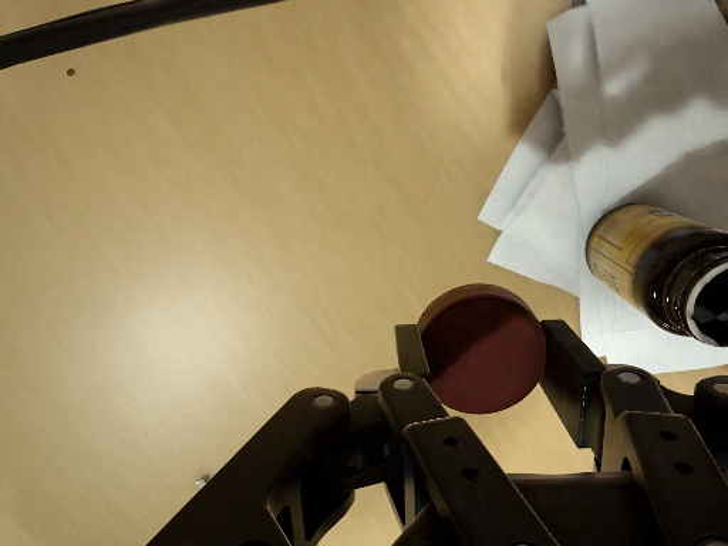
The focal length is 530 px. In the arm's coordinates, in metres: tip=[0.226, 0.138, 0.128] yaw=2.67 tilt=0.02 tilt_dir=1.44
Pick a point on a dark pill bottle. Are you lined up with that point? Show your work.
Dark pill bottle: at (694, 282)
Spot straight below the gripper: (431, 246)
Offset right in the picture ~ 0.086 m
Offset up in the picture ~ 0.009 m (measured parallel to the ground, though from here the point appears below the landing spot)
Picture right, in the arm's axes = (cos(yaw), sin(yaw)) = (cos(2.67), sin(2.67)) = (-0.891, 0.454)
Picture up, in the arm's axes = (-sin(yaw), cos(yaw)) = (-0.454, -0.891)
Move = offset right * picture right + offset up * picture up = 0.086 * (-0.891, 0.454) + 0.009 * (-0.454, -0.891) = (-0.081, 0.031) m
Goal = tip + move = (0.226, 0.138) + (-0.081, 0.031) = (0.145, 0.169) m
Distance to move = sqrt((-0.081)**2 + 0.031**2) = 0.087 m
Lined up (within 0.02 m)? 0.087 >= 0.02, so no
